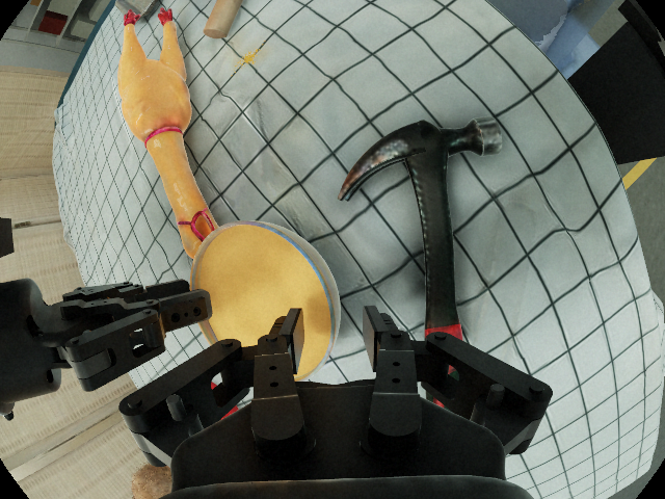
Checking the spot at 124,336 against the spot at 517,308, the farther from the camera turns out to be the spot at 517,308.
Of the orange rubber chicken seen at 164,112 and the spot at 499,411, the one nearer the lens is the spot at 499,411.
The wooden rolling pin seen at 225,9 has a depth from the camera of 17.8 centimetres.
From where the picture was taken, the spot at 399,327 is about 19.2 centimetres away.
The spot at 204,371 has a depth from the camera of 8.0 centimetres.
